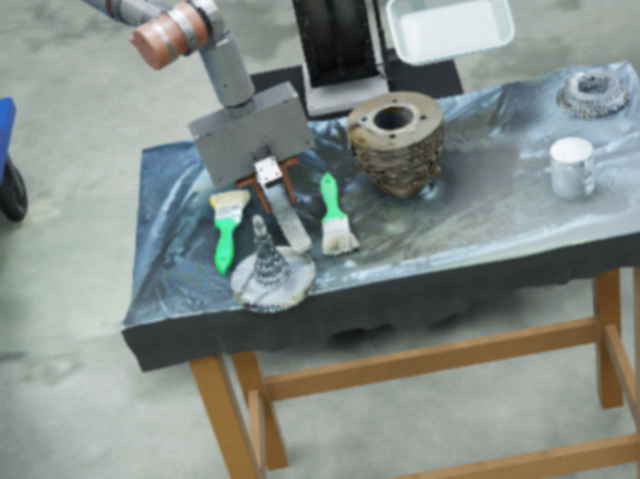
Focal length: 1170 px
**For this image, determine the depth of the metal gear at [579, 105]. Round it. Tell me briefly.**
The depth is 1.7 meters.

**check: width of the brown metal cylinder at [396, 136] < 0.074 meters? (Y/N)**
N.

**Does the silver piston at [572, 184] measure wider than 0.089 meters across? (Y/N)**
N.

**Tell me how far into the scene the green paintbrush at [219, 202] sits, measured from the camera. Round it. Tell me briefly.**
I'd estimate 1.7 meters.

**what's the real distance the metal gear at [579, 105] to the green paintbrush at [219, 202]
Round it. Tell me briefly.**
Just about 0.5 meters.

**Distance of the brown metal cylinder at [396, 136] from the lens? Round it. Tell me briefly.**
It's roughly 1.6 meters from the lens.

